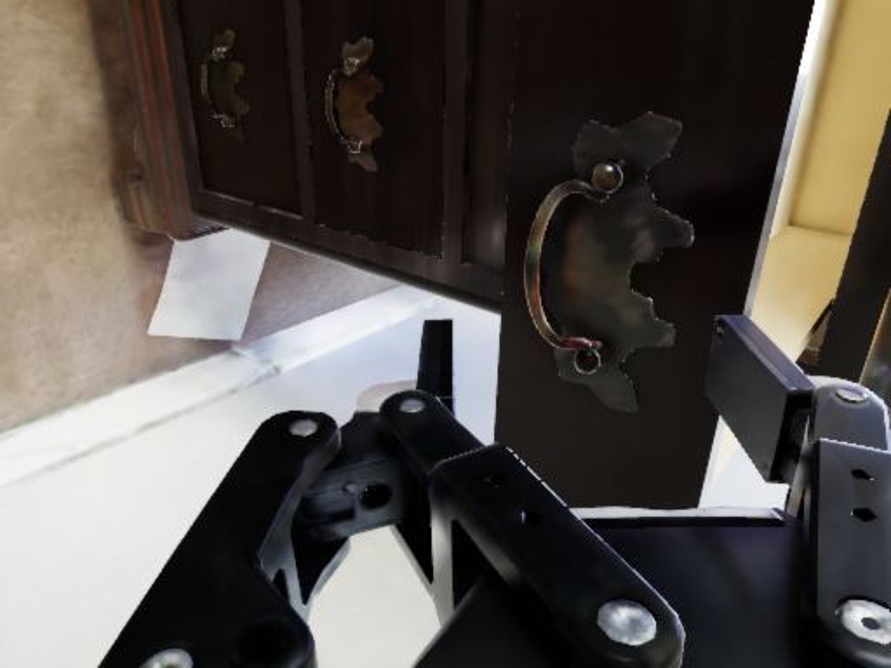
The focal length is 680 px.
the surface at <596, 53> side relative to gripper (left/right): right
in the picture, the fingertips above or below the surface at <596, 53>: below
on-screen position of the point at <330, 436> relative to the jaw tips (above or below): below
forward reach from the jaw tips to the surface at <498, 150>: 13 in
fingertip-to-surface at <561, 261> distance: 3 in
